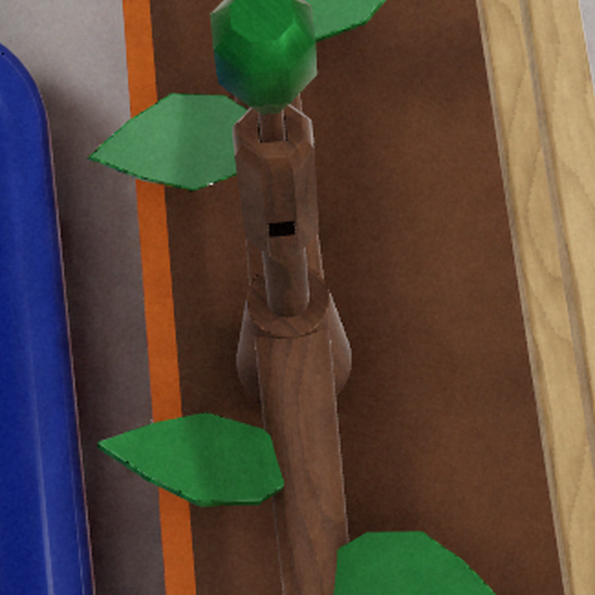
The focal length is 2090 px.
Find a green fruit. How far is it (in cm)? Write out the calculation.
Location: (270, 19)
Edges: (216, 67), (316, 58)
Apparent span = √((316 - 216)² + (67 - 58)²) = 100 px
Physical span ≈ 1.5 cm
Distance from the camera = focal length × physical span / apparent span = 2090 × 1.5 / 100 = 31.4 cm
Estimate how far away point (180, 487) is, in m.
0.384
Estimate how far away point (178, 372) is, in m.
0.433
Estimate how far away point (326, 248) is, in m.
0.445
